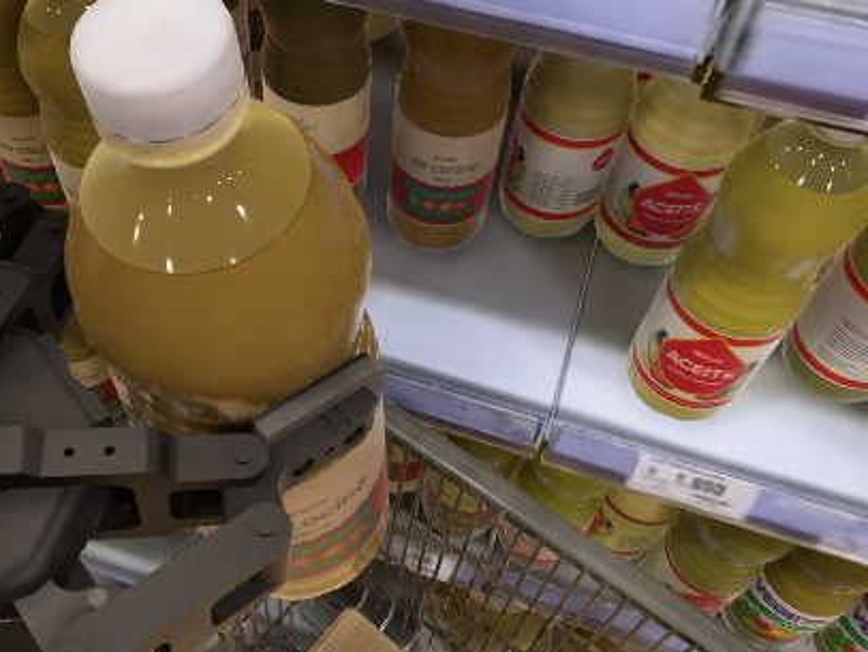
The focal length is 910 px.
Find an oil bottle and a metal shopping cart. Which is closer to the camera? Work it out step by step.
Oil bottle: at (760, 219), depth ≈ 47.1 cm
Metal shopping cart: at (441, 454), depth ≈ 56.0 cm
Depths: 47.1 < 56.0
Closer: oil bottle
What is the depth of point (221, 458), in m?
0.21
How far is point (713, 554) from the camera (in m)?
0.74
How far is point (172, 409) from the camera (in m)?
0.23
